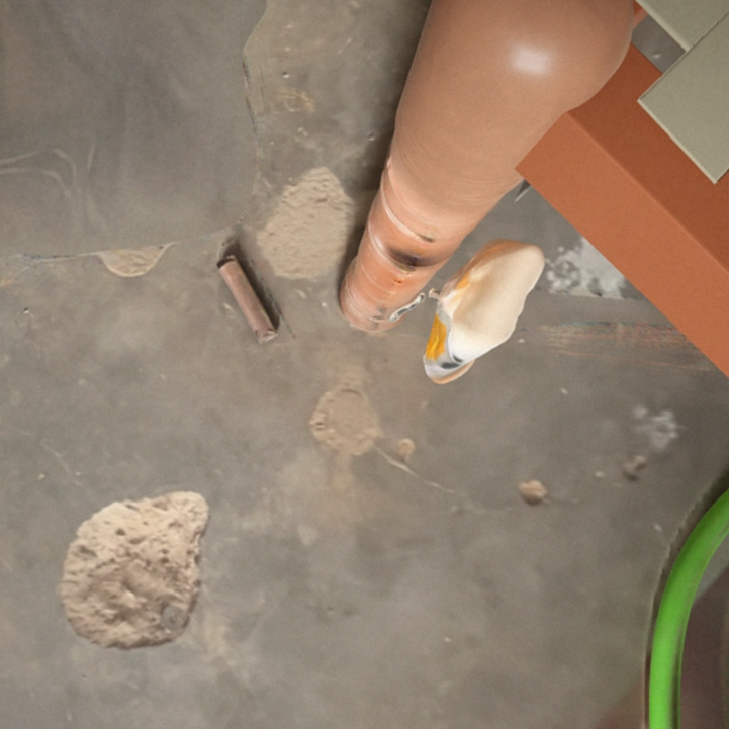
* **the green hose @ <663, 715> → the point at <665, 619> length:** 103mm
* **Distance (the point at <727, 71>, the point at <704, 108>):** 22mm
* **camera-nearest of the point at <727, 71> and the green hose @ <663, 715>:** The point at <727, 71>
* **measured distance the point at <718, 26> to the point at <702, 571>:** 702mm
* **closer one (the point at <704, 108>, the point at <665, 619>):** The point at <704, 108>
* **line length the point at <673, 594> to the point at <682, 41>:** 699mm
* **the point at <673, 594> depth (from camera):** 822mm
